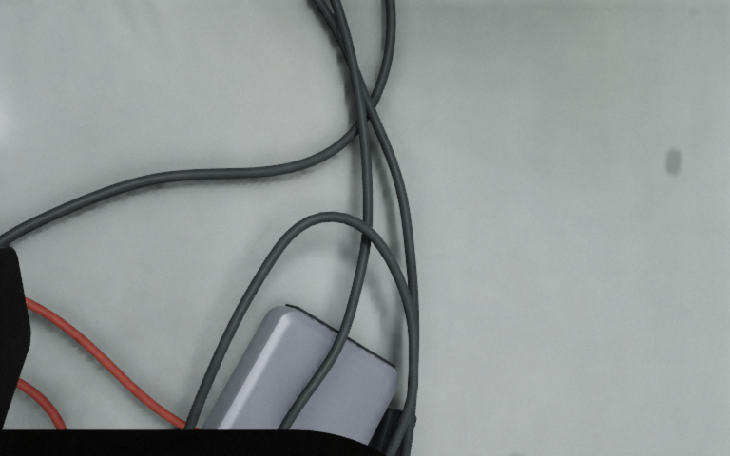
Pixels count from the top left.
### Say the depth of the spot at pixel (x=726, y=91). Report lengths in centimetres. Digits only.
47.2

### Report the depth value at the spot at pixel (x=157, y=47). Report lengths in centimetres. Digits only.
34.8

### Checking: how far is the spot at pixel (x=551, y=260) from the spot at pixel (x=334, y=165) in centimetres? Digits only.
12.1

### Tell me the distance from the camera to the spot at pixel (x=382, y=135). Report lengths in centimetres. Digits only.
37.0

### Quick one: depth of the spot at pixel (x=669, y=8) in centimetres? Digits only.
45.5

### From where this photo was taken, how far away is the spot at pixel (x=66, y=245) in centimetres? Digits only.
33.3

